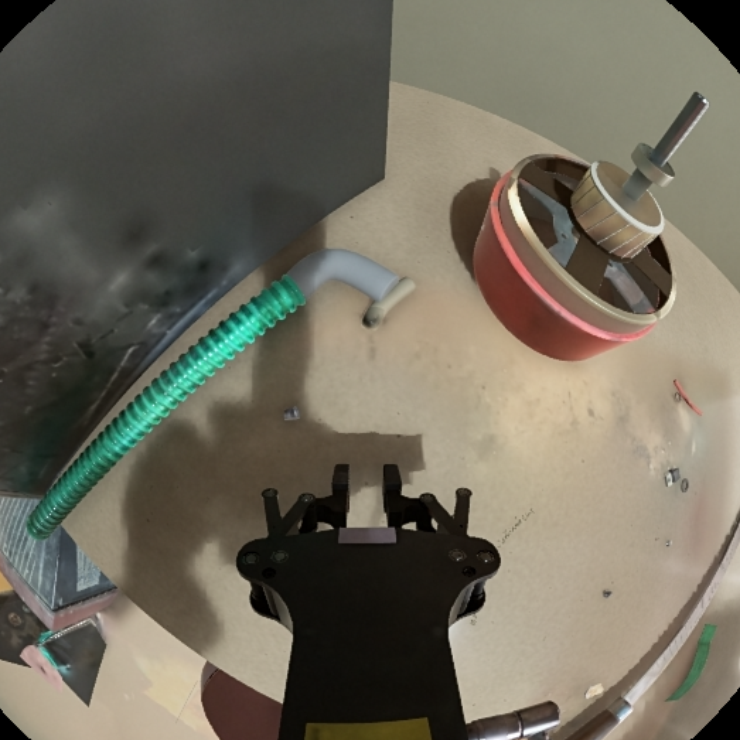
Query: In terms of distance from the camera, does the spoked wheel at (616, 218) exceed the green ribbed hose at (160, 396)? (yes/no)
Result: No.
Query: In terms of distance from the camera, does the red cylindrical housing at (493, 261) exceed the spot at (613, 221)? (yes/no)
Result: Yes.
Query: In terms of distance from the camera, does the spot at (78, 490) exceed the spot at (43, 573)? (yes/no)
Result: No.
